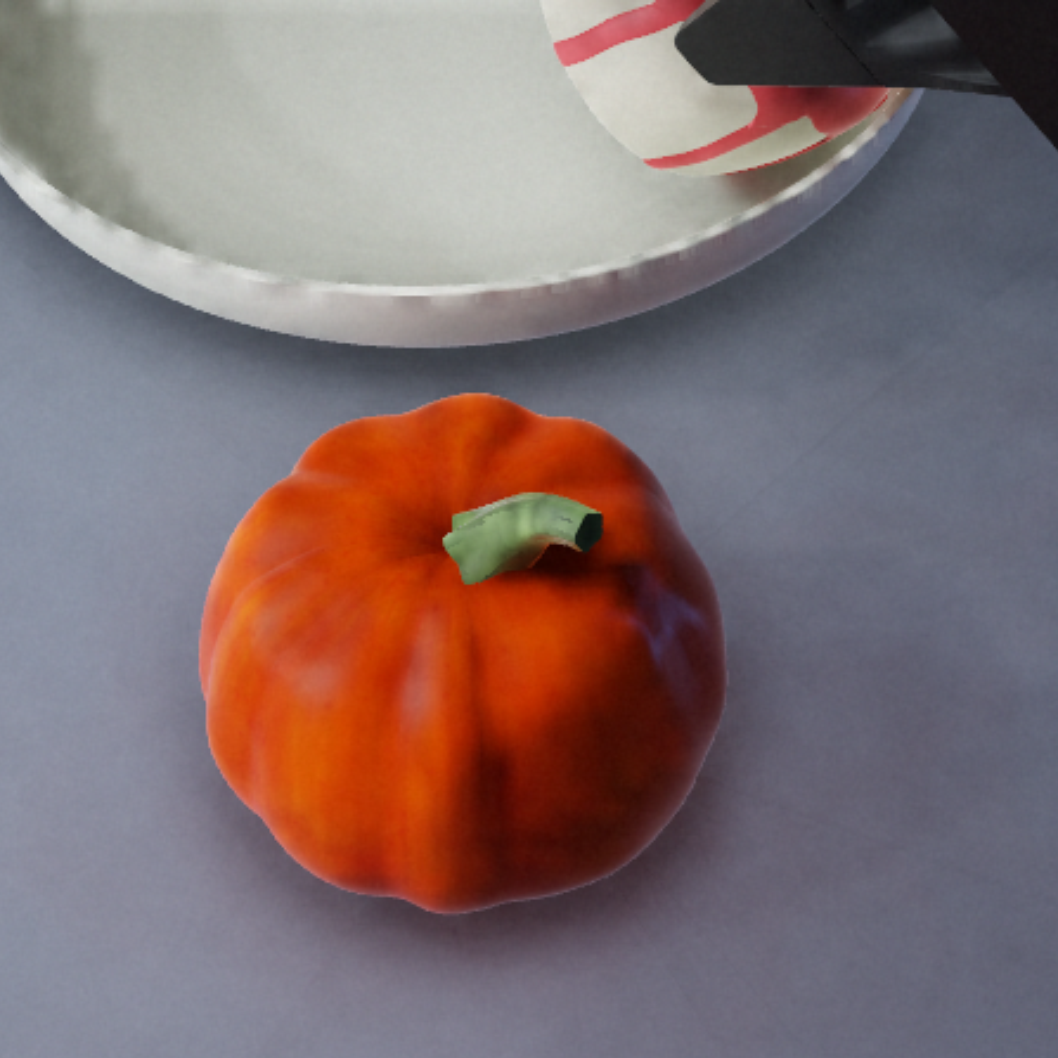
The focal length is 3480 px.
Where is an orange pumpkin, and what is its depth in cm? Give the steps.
Location: (443, 711)
Edge pixels: (206, 705), (719, 602)
Apparent size = sqrt((719 - 206)**2 + (705 - 602)**2) = 523 px
Real size ~ 7.8 cm
Distance = focal length * real size / apparent size = 3480 * 7.8 / 523 = 51.9 cm
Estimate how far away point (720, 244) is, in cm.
59.0
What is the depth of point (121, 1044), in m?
0.522
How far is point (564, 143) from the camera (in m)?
0.644
